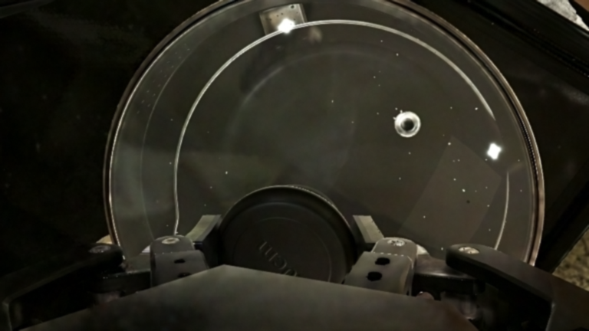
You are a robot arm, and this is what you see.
What distance separates the point at (x=571, y=223) from the camera? -> Roughly 13.3 inches.
How far is the point at (x=532, y=14) from me, looking through this camera? -> Roughly 12.4 inches.
The point at (x=429, y=260) or the point at (x=38, y=25): which one is farther away from the camera? -> The point at (x=38, y=25).
For this photo, is the point at (x=360, y=299) or the point at (x=545, y=249) closer to the camera? -> The point at (x=360, y=299).
What depth would a depth sensor at the camera report for the point at (x=90, y=73)? -> Roughly 14.8 inches.
What is the direct line distance between the point at (x=90, y=73) and the point at (x=429, y=260)? -> Roughly 13.9 inches.
